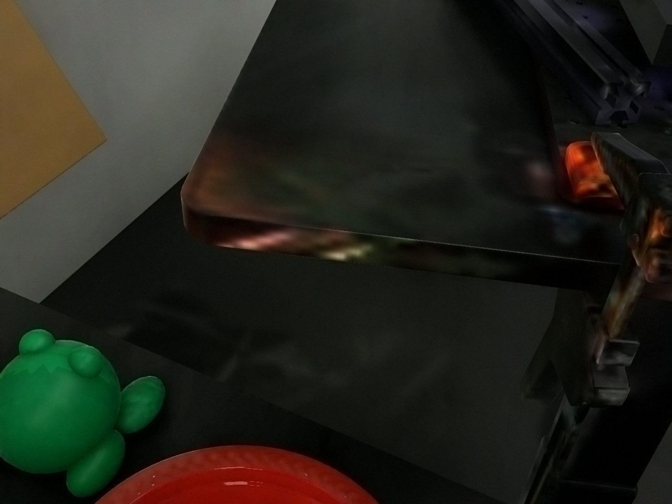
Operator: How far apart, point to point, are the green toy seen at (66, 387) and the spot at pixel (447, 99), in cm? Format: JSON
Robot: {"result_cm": 27.3}
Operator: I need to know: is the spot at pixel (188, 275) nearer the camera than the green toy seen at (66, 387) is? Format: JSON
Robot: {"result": false}
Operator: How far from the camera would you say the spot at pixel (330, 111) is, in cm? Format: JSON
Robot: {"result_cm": 42.5}
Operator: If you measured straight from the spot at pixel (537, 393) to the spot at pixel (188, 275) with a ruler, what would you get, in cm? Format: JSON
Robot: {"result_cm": 127.3}
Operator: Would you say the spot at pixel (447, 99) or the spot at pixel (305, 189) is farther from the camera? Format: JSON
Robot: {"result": "spot at pixel (447, 99)"}
